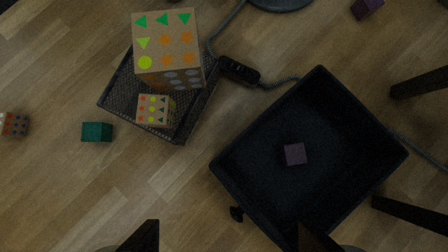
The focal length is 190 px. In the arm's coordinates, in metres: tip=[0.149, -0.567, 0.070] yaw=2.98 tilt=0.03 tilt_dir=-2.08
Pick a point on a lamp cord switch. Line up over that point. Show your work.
Lamp cord switch: pixel (251, 80)
Going straight down, the gripper lands at: (225, 189)
Offset right in the picture ~ 0.037 m
Offset up in the picture ~ 0.148 m
Picture right, in the arm's axes = (cos(yaw), sin(yaw)) = (cos(2.98), sin(2.98)) = (-0.987, 0.161)
Picture up, in the arm's axes = (-sin(yaw), cos(yaw)) = (-0.161, -0.987)
Move = offset right * picture right + offset up * picture up = 0.037 * (-0.987, 0.161) + 0.148 * (-0.161, -0.987) = (-0.060, -0.140) m
Goal = tip + move = (0.149, -0.567) + (-0.060, -0.140) = (0.089, -0.707) m
Length of the move = sqrt((-0.060)**2 + (-0.140)**2) = 0.152 m
Lined up already (within 0.02 m)? 0.152 >= 0.02, so no
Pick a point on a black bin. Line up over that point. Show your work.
Black bin: pixel (328, 190)
Going straight down, the gripper lands at: (225, 189)
Offset right in the picture ~ 0.130 m
Offset up in the picture ~ 0.002 m
Picture right, in the arm's axes = (cos(yaw), sin(yaw)) = (cos(2.98), sin(2.98)) = (-0.987, 0.161)
Picture up, in the arm's axes = (-sin(yaw), cos(yaw)) = (-0.161, -0.987)
Move = offset right * picture right + offset up * picture up = 0.130 * (-0.987, 0.161) + 0.002 * (-0.161, -0.987) = (-0.129, 0.019) m
Goal = tip + move = (0.149, -0.567) + (-0.129, 0.019) = (0.020, -0.548) m
Length of the move = sqrt((-0.129)**2 + 0.019**2) = 0.130 m
Lined up already (within 0.02 m)? 0.130 >= 0.02, so no
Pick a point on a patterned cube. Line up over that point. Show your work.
Patterned cube: pixel (165, 32)
Going straight down, the gripper lands at: (225, 189)
Offset right in the picture ~ -0.052 m
Offset up in the picture ~ 0.153 m
Picture right, in the arm's axes = (cos(yaw), sin(yaw)) = (cos(2.98), sin(2.98)) = (-0.987, 0.161)
Picture up, in the arm's axes = (-sin(yaw), cos(yaw)) = (-0.161, -0.987)
Move = offset right * picture right + offset up * picture up = -0.052 * (-0.987, 0.161) + 0.153 * (-0.161, -0.987) = (0.027, -0.159) m
Goal = tip + move = (0.149, -0.567) + (0.027, -0.159) = (0.176, -0.726) m
Length of the move = sqrt(0.027**2 + (-0.159)**2) = 0.161 m
Lined up already (within 0.02 m)? 0.161 >= 0.02, so no
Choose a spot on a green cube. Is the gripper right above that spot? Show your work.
Green cube: pixel (98, 134)
Going straight down, the gripper lands at: (225, 189)
Offset right in the picture ~ -0.161 m
Offset up in the picture ~ 0.073 m
Picture right, in the arm's axes = (cos(yaw), sin(yaw)) = (cos(2.98), sin(2.98)) = (-0.987, 0.161)
Picture up, in the arm's axes = (-sin(yaw), cos(yaw)) = (-0.161, -0.987)
Move = offset right * picture right + offset up * picture up = -0.161 * (-0.987, 0.161) + 0.073 * (-0.161, -0.987) = (0.147, -0.098) m
Goal = tip + move = (0.149, -0.567) + (0.147, -0.098) = (0.296, -0.665) m
Length of the move = sqrt(0.147**2 + (-0.098)**2) = 0.177 m
Lined up (within 0.02 m)? 0.177 >= 0.02, so no
